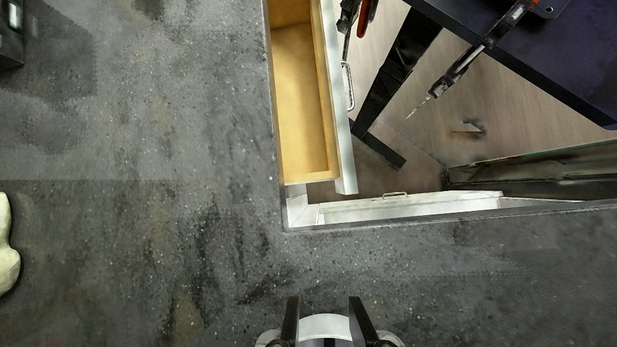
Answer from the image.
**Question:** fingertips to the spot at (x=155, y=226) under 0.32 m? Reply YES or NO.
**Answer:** YES

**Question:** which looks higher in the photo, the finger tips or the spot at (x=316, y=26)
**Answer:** In the photo, the spot at (x=316, y=26) appears higher than the finger tips.

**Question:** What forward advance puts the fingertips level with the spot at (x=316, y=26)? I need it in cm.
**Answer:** Still 17.2 cm.

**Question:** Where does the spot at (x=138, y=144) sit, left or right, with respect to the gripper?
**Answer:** Hmm, left.

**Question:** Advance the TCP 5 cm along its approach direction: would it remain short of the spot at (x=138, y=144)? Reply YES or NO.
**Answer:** YES

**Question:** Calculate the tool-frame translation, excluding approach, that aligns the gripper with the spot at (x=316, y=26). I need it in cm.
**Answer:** The gripper should go 0.4 cm right and 36.4 cm up.

